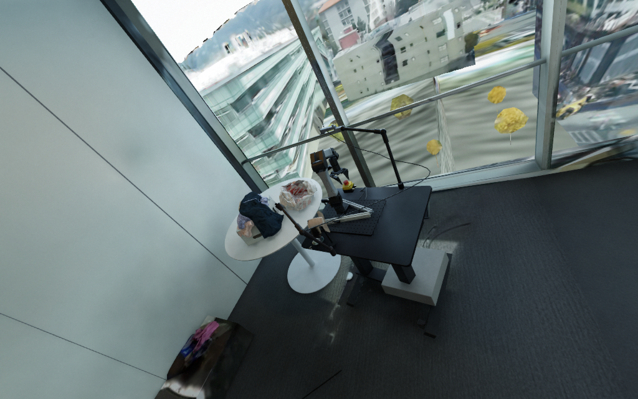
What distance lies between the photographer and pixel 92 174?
181.6 cm

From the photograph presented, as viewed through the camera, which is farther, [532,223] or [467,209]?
[467,209]

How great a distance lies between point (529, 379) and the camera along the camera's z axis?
131.2 cm

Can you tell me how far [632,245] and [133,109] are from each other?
379.8cm

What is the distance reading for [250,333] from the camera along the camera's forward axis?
7.491 feet

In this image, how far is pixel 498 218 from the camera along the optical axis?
2.074m

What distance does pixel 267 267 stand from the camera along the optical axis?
9.678 feet

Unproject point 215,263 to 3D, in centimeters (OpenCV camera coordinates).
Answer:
(-110.8, 68.2, 257.5)

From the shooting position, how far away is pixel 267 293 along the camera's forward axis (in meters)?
2.640

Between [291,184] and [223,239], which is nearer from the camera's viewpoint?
[291,184]

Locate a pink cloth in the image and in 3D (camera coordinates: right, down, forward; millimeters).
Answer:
(205, 333), at (-1013, 1198, 2160)

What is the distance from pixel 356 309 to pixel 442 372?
0.720m

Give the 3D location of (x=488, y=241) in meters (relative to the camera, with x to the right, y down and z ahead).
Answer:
(1.385, 0.343, 1.966)

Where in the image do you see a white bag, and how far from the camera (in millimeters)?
(289, 198), 2021 millimeters

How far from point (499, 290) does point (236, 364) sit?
220.0 cm

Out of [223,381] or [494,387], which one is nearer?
[494,387]

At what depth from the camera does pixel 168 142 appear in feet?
7.554

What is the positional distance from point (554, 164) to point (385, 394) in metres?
2.368

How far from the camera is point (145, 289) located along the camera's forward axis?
79.61 inches

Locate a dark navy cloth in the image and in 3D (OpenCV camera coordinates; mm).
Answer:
(267,226), at (-391, 206, 1836)
